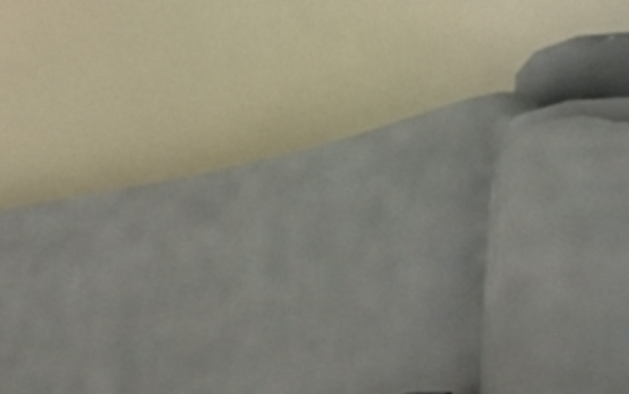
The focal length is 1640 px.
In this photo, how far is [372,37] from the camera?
0.163m

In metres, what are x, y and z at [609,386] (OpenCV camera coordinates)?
(0.015, 0.010, 0.084)

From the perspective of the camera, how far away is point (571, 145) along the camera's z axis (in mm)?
95

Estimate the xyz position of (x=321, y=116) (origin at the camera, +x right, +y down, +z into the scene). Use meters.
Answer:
(0.001, -0.008, 0.163)

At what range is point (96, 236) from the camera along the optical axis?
0.137 metres

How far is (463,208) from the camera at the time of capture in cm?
10.9

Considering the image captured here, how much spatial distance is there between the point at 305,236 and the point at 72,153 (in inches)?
2.10

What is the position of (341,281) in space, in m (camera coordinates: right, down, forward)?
(0.002, 0.006, 0.118)

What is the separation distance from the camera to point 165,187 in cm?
13.5

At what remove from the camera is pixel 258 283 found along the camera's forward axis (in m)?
0.125

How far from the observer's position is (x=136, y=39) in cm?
17.0

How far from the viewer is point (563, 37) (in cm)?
15.8

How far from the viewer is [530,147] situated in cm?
9.7
